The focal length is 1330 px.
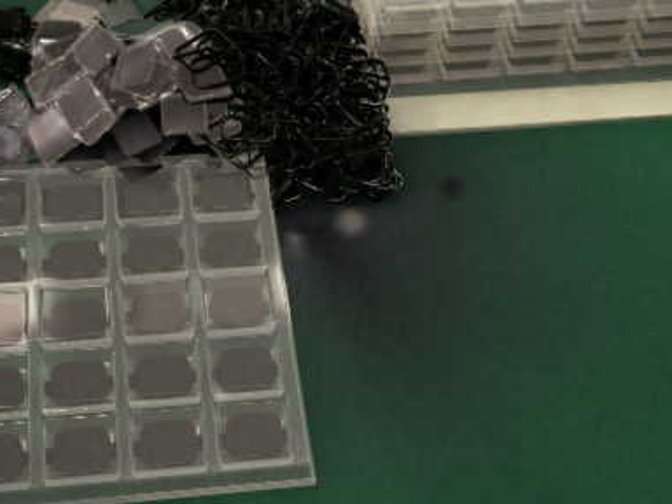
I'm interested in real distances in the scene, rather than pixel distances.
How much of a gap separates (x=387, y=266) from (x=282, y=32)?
215 millimetres

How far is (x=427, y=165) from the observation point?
113.5cm

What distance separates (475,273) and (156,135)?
28.0 centimetres

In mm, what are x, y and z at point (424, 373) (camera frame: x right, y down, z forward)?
(67, 92, 1003)

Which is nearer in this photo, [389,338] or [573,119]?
[389,338]

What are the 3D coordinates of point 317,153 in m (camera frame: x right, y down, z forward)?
(-0.015, -0.081, 1.094)

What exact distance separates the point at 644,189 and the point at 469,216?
0.16m

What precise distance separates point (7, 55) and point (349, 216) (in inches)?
13.04

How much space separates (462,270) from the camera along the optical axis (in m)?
1.07

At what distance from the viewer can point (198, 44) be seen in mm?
1109

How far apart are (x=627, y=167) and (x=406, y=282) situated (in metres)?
0.24

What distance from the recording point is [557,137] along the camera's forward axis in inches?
45.96

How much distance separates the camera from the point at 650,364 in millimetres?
1024

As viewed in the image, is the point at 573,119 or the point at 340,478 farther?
the point at 573,119

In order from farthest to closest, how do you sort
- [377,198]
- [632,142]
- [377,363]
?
[632,142], [377,198], [377,363]

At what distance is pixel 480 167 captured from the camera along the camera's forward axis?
1138 millimetres

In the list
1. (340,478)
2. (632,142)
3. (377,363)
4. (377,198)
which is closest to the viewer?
(340,478)

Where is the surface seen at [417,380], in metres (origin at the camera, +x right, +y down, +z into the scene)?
(0.061, 0.097, 0.999)

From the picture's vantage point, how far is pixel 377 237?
1082mm

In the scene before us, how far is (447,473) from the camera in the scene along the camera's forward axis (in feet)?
3.12

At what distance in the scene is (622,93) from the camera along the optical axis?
1.20 metres

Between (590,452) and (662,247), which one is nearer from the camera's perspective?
(590,452)

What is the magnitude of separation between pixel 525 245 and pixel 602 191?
0.10 meters
